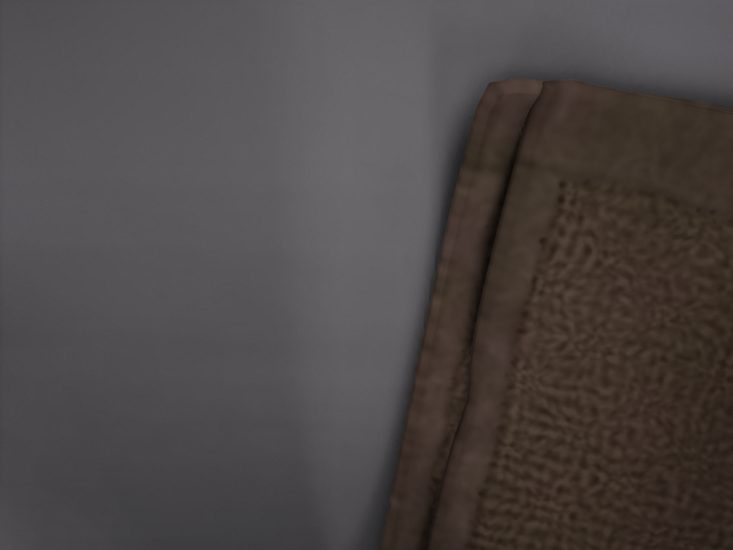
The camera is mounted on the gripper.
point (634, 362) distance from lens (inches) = 5
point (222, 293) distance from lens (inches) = 5
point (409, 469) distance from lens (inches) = 5
